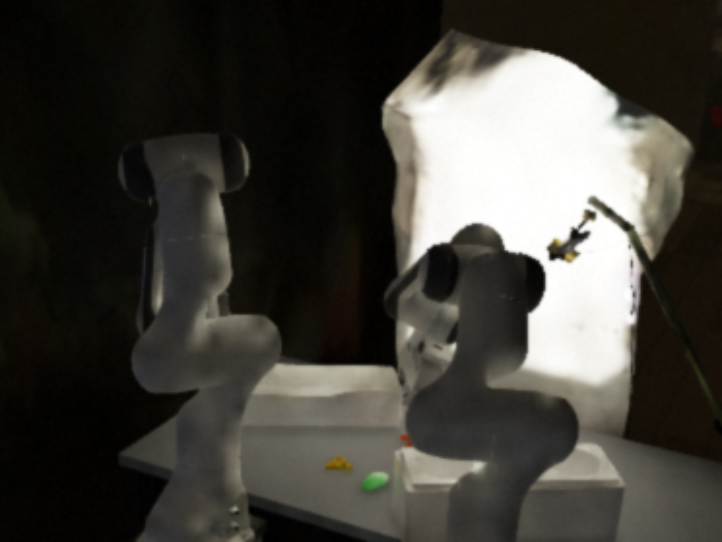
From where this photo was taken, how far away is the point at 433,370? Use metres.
approximately 2.24 metres

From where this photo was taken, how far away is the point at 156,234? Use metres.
approximately 1.99 metres

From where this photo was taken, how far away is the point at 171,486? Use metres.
approximately 1.82 metres

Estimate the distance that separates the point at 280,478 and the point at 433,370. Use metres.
approximately 0.40 metres

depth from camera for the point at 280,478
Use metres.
approximately 2.08 metres

